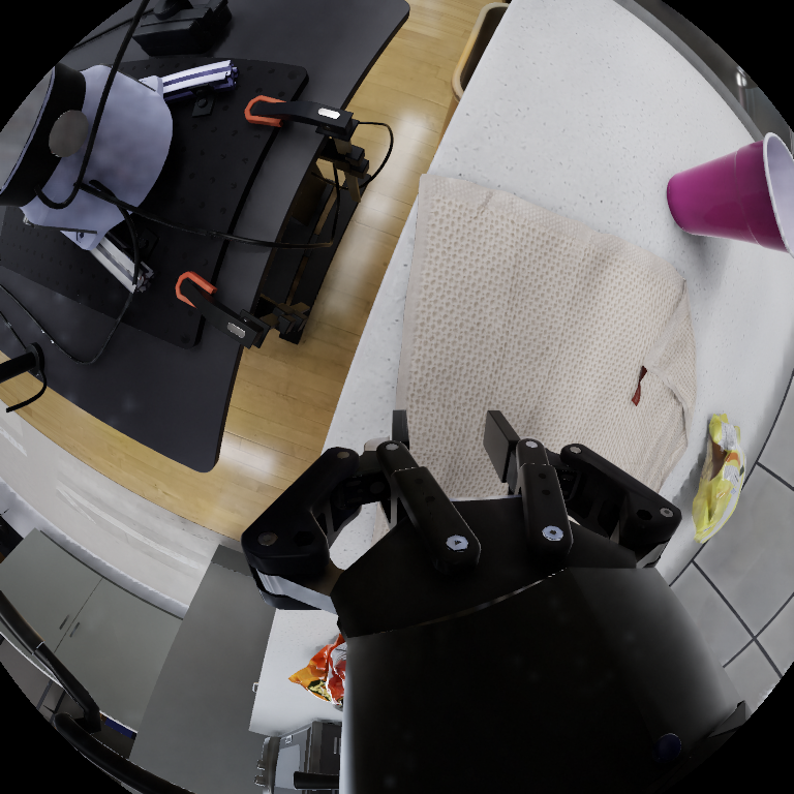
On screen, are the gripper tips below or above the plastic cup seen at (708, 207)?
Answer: The gripper tips appear below the plastic cup seen at (708, 207) in the camera image.
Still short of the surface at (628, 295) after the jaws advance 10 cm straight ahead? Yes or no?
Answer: no
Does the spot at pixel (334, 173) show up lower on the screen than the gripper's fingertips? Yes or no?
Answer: No.
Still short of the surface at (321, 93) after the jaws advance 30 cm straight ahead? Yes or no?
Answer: no
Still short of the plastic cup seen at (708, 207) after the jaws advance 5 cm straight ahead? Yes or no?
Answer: no
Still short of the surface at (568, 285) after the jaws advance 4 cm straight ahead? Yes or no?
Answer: yes
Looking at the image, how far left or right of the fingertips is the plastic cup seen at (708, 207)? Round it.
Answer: About 8 in right, I think.
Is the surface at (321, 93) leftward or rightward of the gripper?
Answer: That's left.
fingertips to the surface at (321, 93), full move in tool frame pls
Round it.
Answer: You'd move 4 in left, 11 in up and 6 in forward.
